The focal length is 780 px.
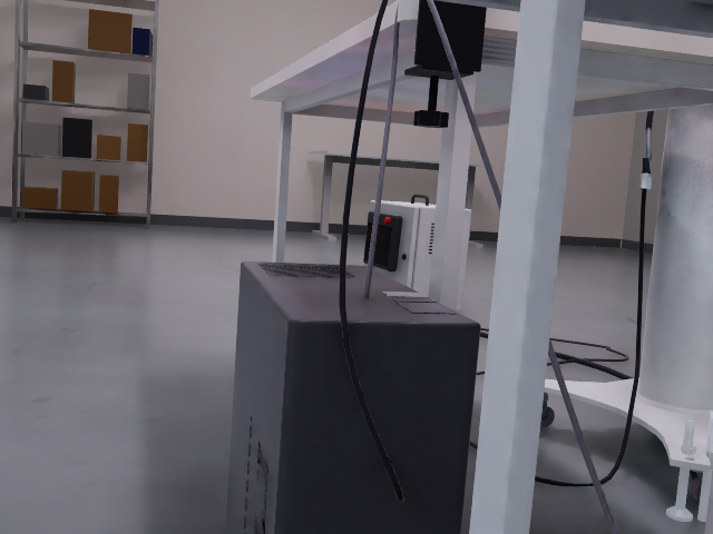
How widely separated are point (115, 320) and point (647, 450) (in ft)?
5.755

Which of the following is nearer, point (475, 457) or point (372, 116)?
point (475, 457)

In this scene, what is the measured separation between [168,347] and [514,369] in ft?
6.582

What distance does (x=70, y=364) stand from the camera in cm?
206.6

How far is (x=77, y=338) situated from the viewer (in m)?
2.359

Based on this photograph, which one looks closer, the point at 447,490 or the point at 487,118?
the point at 447,490

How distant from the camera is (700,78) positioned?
3.294 feet

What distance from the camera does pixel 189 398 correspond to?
72.35 inches

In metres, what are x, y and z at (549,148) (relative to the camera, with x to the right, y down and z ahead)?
(0.105, -0.064, 0.423)

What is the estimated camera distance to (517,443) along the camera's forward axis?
440 mm

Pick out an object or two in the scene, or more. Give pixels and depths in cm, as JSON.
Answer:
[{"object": "side table", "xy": [523, 279], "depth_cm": 43.4}]

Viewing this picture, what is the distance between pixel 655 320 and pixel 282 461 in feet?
3.800

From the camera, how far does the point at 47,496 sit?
1.260m

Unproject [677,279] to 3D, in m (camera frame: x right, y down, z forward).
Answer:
(0.653, 0.026, 1.584)

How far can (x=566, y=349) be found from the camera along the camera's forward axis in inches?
106.51

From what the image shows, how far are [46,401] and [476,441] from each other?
958 mm

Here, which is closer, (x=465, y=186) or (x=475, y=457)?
(x=465, y=186)

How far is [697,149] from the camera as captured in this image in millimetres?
1545
